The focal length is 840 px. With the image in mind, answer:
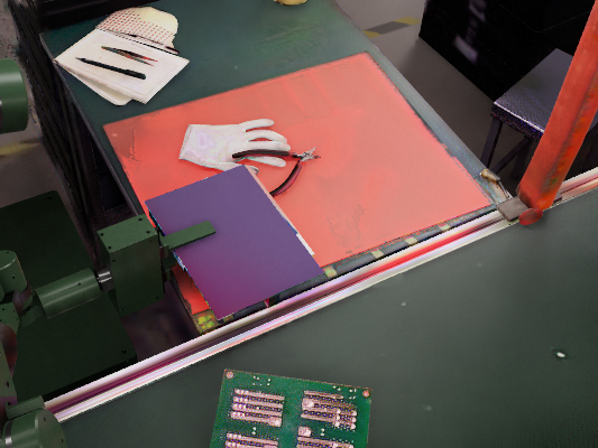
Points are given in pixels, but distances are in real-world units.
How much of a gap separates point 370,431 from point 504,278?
338 mm

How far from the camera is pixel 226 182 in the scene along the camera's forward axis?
1.291 meters

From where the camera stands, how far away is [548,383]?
1.161m

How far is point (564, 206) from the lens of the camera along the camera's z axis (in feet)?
4.521

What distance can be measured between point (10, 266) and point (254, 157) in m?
0.469

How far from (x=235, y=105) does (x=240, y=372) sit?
58.9cm

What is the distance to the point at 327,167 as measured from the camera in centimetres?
140.4

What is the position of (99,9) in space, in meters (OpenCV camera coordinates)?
(-0.401, -0.432, 1.689)

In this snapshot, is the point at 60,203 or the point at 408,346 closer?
the point at 408,346

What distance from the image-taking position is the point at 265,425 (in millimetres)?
1025

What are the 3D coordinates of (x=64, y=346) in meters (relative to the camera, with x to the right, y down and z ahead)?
(-0.477, 0.250, 1.711)

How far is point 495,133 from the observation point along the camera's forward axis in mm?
2009

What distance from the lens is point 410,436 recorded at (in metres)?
1.100

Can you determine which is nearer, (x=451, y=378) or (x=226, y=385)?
(x=226, y=385)

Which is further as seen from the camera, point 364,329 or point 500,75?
point 500,75

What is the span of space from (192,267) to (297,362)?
19.9cm

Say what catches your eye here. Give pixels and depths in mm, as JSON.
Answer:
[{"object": "red mat", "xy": [334, 196], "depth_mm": 1363}, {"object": "white notepad", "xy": [112, 86], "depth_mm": 1500}, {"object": "rectangular block", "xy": [223, 268], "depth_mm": 1185}, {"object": "white glove", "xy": [198, 142], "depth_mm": 1416}, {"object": "red wrapped post", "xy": [580, 90], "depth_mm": 1166}]

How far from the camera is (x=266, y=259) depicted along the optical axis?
3.939 ft
